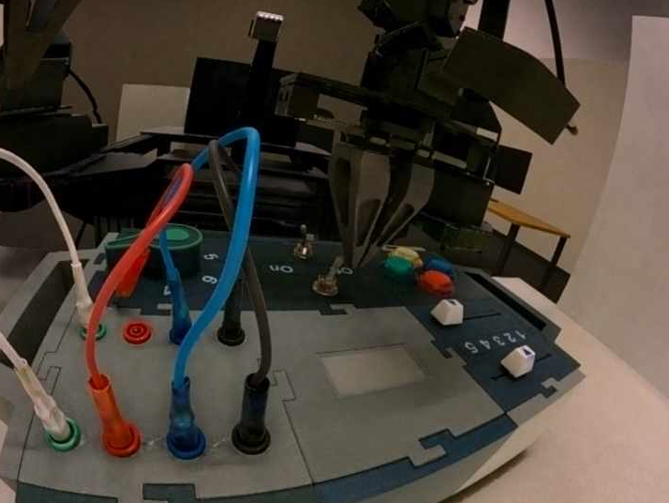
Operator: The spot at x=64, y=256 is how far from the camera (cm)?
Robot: In this image, the depth of the spot at x=64, y=256 is roughly 15.3 cm.
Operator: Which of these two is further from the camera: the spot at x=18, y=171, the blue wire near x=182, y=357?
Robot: Ranking the spot at x=18, y=171 and the blue wire near x=182, y=357 by depth, the farther comes out as the spot at x=18, y=171.
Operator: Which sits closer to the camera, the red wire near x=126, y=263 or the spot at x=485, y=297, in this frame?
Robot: Weighing the red wire near x=126, y=263 against the spot at x=485, y=297 for camera distance, the nearer is the red wire near x=126, y=263.
